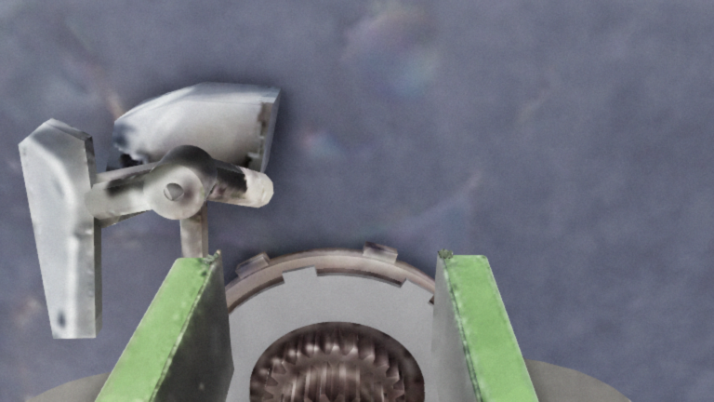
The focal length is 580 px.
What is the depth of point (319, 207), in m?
0.191
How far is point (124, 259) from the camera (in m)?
0.199
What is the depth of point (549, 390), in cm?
6.9
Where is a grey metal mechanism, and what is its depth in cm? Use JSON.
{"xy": [174, 153], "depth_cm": 12.0}
